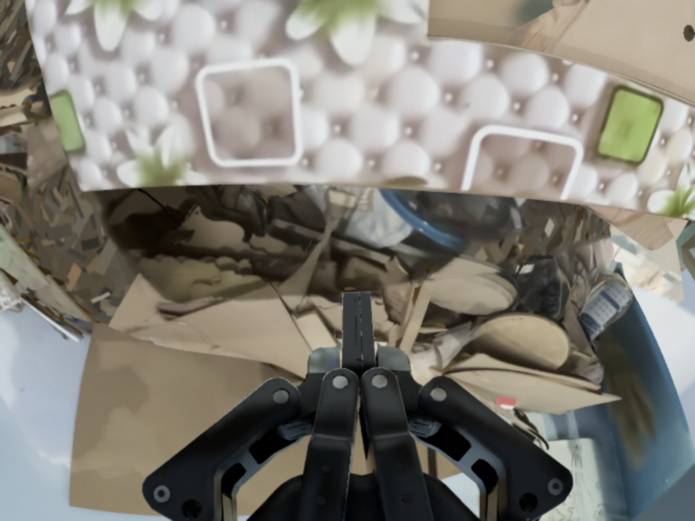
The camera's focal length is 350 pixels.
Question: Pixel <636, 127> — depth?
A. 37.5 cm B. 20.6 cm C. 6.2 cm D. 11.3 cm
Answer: B.

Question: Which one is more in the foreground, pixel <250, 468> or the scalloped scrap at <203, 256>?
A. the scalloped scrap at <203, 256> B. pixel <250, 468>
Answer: B.

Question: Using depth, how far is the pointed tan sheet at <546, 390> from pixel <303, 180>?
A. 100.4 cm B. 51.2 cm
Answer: A.

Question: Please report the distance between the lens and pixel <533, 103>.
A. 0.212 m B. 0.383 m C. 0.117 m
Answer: A.

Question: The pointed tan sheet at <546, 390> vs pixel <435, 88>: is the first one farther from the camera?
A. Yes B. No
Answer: A.

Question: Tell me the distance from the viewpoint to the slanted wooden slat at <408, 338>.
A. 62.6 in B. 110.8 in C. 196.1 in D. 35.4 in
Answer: D.

